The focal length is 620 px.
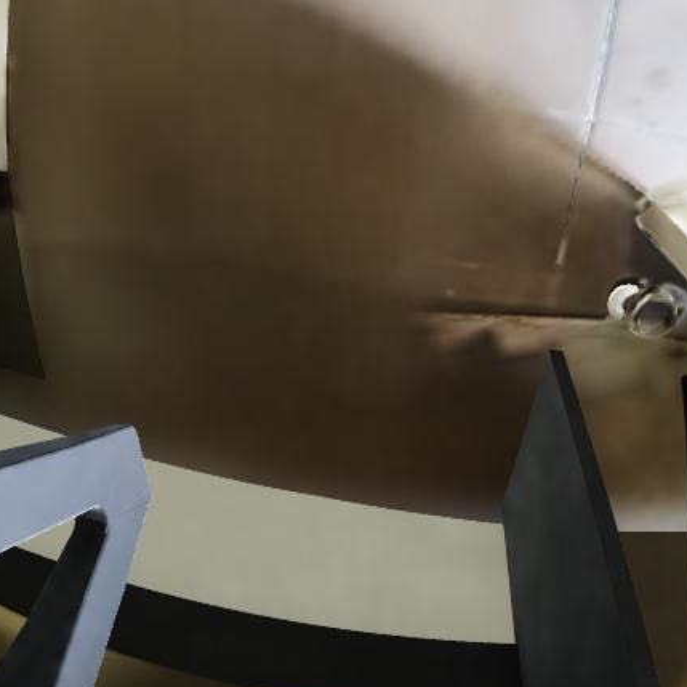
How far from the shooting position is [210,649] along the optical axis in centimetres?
102.4

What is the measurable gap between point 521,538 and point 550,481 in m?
0.204

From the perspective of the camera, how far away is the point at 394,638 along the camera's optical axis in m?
1.079

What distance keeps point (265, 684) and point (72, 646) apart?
1.065 meters

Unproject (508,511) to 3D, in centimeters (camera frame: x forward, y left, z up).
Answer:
(133.0, -35.8, -38.6)

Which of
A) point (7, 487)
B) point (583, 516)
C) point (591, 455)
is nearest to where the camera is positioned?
point (7, 487)

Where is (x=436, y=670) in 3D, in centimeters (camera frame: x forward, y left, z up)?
(102.0, -14.8, -60.0)

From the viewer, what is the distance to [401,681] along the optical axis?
0.999 meters

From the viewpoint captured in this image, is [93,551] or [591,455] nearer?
[93,551]

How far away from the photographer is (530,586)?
1053 mm

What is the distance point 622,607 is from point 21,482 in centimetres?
76.4

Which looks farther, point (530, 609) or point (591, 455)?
point (530, 609)

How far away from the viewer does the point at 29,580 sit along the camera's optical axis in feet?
3.535

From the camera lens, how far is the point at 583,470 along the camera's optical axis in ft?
2.880

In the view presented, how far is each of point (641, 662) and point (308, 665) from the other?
0.616 metres

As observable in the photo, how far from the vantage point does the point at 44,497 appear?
70 millimetres

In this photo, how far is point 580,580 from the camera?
80.7 cm

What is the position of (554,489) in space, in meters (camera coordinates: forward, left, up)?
(1.006, -0.353, -0.259)

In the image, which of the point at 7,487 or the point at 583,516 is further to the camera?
the point at 583,516

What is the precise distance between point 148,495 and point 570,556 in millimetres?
904

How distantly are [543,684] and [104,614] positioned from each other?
100.6cm

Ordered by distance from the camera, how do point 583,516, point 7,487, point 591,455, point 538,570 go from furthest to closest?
point 538,570, point 591,455, point 583,516, point 7,487

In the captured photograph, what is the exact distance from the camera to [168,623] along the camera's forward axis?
1.058 m
